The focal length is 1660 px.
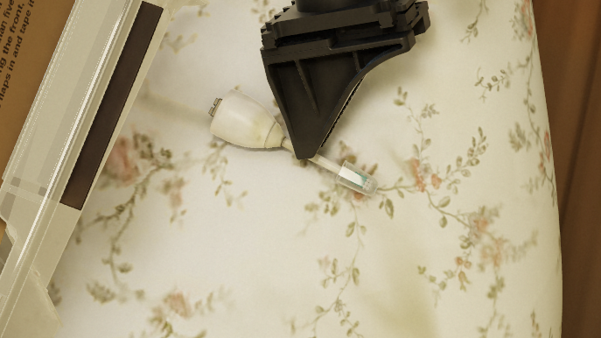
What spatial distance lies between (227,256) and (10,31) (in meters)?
0.317

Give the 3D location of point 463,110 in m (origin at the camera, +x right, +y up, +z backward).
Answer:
(0.115, 0.041, -1.177)

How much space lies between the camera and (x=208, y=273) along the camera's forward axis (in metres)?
1.156

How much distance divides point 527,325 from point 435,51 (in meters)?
0.210

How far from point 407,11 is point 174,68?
19.8cm

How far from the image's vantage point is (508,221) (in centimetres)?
119.4

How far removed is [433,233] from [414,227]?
0.049 ft

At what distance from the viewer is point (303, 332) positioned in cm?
114.3

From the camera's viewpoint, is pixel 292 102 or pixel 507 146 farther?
pixel 507 146

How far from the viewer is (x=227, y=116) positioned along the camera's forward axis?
3.745 feet

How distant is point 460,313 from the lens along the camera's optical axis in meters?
1.163

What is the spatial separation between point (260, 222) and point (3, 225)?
0.266 meters

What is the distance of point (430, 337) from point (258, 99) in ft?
0.676

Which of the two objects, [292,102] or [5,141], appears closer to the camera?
[5,141]

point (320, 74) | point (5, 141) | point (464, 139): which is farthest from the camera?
point (464, 139)

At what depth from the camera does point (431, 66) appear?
3.842ft

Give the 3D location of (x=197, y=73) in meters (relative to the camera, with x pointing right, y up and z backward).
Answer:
(-0.073, 0.068, -1.181)

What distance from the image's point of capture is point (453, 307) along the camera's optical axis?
1.161m

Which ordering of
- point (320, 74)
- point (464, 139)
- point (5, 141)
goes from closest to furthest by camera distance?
point (5, 141), point (320, 74), point (464, 139)

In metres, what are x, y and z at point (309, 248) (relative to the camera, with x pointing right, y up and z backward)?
(0.006, -0.055, -1.152)

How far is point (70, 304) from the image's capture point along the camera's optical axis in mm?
1161

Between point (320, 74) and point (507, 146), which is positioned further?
point (507, 146)

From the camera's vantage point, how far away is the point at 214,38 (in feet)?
3.885
